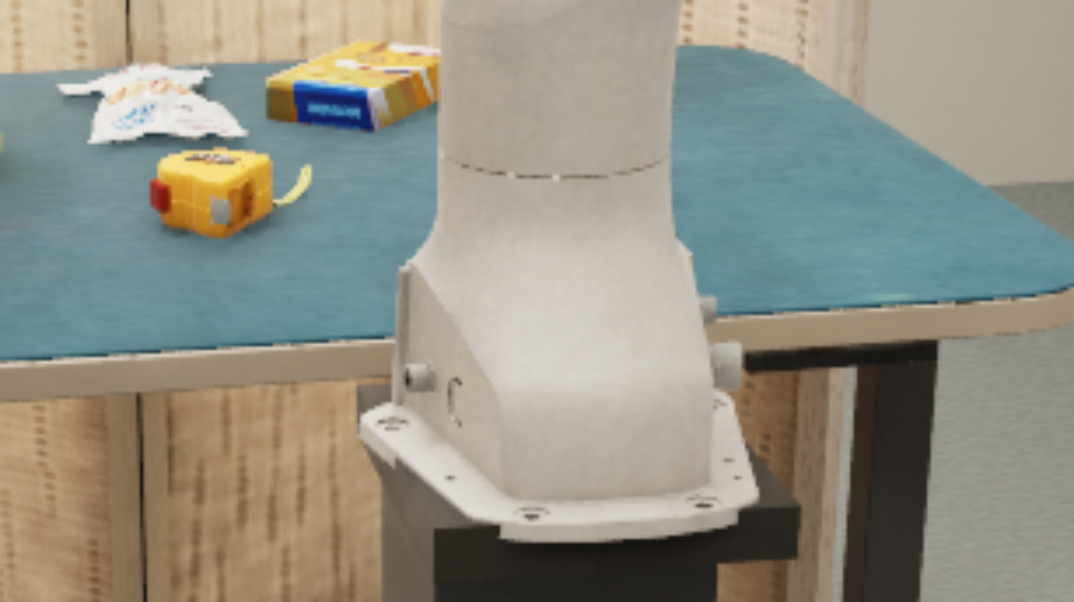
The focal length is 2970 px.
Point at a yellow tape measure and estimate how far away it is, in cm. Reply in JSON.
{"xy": [218, 190], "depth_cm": 182.6}
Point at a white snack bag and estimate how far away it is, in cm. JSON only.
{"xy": [162, 96], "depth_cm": 207.4}
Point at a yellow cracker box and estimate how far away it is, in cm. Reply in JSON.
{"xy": [334, 96], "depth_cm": 209.7}
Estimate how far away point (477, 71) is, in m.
1.36
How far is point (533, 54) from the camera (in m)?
1.34
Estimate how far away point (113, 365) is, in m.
1.63
